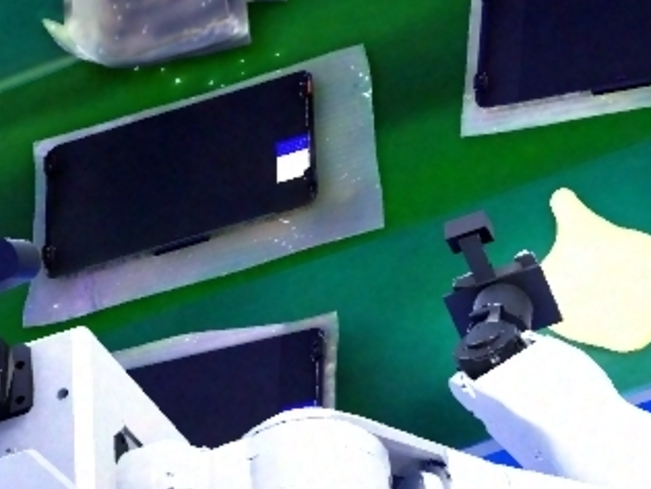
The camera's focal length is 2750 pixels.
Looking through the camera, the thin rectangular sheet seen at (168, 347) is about 298 centimetres away.
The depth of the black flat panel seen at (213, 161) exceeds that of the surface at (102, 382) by 109 centimetres.
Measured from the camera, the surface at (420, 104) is 310 centimetres away.
